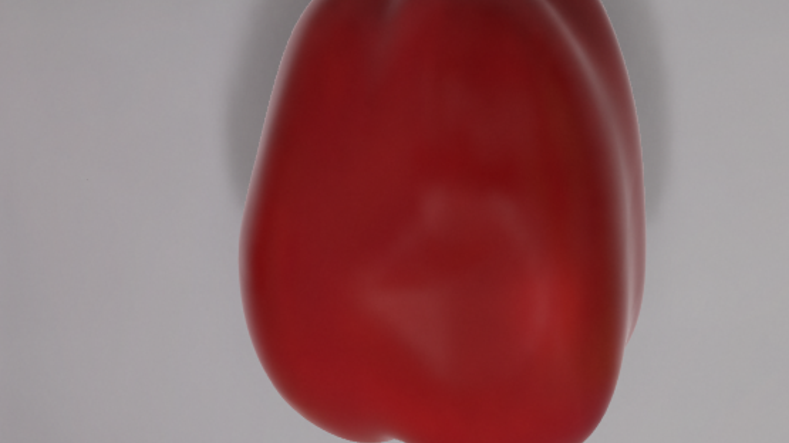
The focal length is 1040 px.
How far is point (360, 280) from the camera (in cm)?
17.3
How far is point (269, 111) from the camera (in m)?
0.184
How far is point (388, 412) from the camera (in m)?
0.183
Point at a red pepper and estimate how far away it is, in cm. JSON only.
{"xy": [405, 135], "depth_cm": 16.5}
